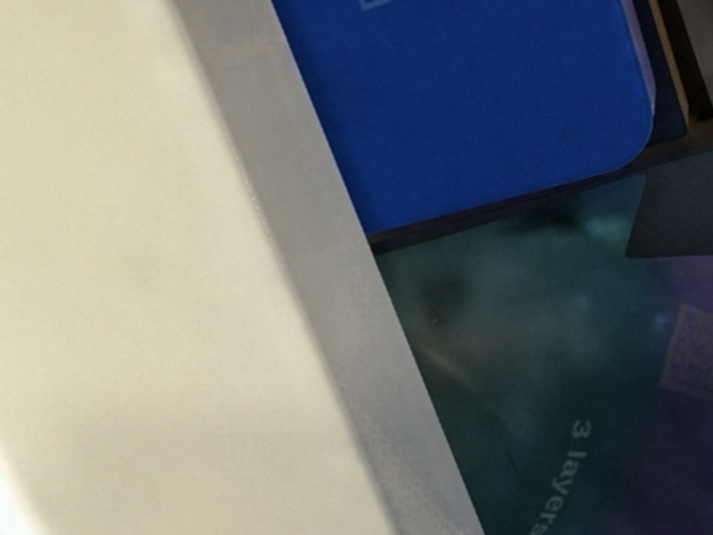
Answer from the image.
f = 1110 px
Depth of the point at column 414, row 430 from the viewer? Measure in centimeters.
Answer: 21.2
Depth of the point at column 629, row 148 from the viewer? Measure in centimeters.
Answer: 29.7
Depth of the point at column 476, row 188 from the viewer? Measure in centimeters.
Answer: 31.3
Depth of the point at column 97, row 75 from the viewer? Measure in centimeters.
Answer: 17.2
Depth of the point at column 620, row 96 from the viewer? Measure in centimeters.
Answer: 29.2
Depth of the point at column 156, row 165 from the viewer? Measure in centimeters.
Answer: 17.6
